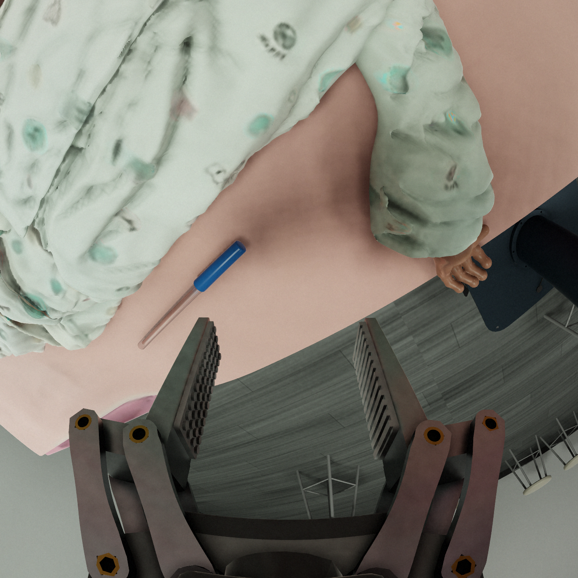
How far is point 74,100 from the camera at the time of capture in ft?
0.238

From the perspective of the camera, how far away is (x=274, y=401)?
4.503ft

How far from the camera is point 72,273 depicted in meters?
0.118

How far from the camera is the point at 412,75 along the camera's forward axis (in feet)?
0.321

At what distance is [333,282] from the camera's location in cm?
19.0

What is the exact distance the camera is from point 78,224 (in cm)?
10.8

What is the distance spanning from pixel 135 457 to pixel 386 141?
155mm

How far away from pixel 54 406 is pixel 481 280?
0.485 metres

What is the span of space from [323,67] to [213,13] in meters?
0.050

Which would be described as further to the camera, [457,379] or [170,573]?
[457,379]

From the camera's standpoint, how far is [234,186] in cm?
15.9

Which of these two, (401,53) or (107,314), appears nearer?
(401,53)

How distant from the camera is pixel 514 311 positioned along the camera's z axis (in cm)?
79.1

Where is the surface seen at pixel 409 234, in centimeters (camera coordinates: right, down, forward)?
(6.2, -2.8, 14.1)

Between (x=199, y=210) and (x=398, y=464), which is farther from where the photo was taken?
(x=199, y=210)

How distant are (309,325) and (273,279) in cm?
4.4

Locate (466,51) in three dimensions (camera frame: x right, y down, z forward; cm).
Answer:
(10.4, -14.0, 11.1)

